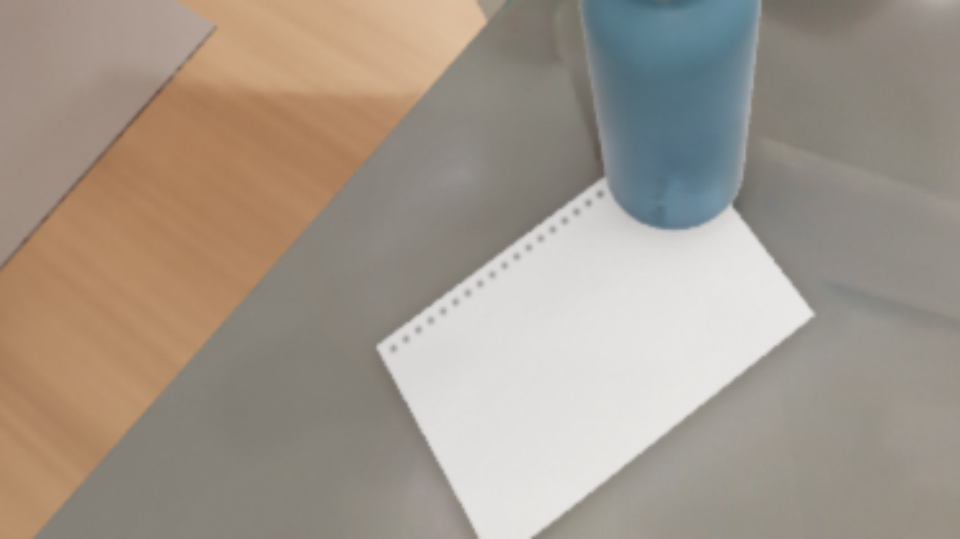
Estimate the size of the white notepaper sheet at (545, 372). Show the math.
Actual span ≈ 18.8 cm
Edges: (436, 455), (745, 223)
Apparent span = sqrt((745 - 436)^2 + (455 - 223)^2) = 386 px
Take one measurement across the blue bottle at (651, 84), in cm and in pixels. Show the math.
Actual span ≈ 6.6 cm
Edges: (591, 88), (753, 78)
Apparent span = sqrt((753 - 591)^2 + (88 - 78)^2) = 162 px
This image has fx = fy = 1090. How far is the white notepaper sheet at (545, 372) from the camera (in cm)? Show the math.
Depth = focal length * actual span / apparent span = 1090 * 18.8 / 386 = 53.1 cm
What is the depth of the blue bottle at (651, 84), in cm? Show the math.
Depth = focal length * actual span / apparent span = 1090 * 6.6 / 162 = 44.4 cm
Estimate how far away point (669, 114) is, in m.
0.43
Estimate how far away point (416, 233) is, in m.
0.57
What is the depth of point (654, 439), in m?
0.51
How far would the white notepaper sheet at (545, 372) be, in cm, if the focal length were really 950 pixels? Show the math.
Depth = focal length * actual span / apparent span = 950 * 18.8 / 386 = 46.3 cm
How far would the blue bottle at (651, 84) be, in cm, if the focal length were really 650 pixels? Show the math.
Depth = focal length * actual span / apparent span = 650 * 6.6 / 162 = 26.5 cm
